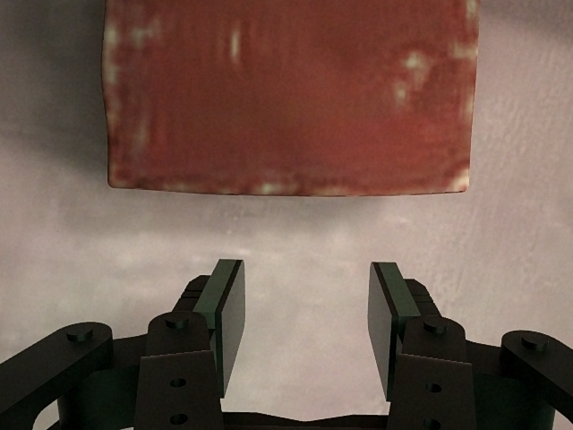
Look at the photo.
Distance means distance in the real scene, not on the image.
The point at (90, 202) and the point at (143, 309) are 1.8 inches apart.
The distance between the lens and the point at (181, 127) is 6.2 inches.
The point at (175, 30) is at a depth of 6.0 inches.
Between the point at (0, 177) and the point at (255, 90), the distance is 4.2 inches.
